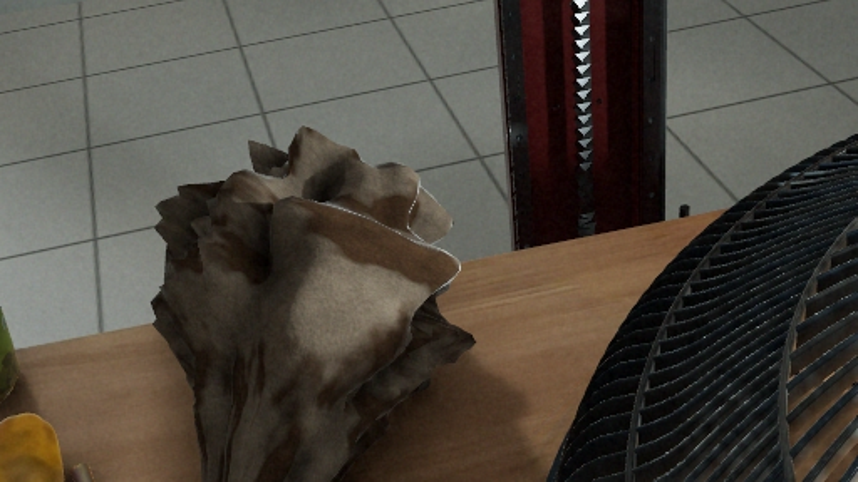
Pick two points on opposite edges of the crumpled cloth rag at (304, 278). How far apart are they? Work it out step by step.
True size ≈ 12.9 cm
Edge pixels: (267, 145), (355, 460)
Size in pixels = √((355 - 267)² + (460 - 145)²) = 327 px
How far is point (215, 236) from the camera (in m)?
0.438
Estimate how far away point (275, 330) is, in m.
0.423
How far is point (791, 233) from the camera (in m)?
0.421
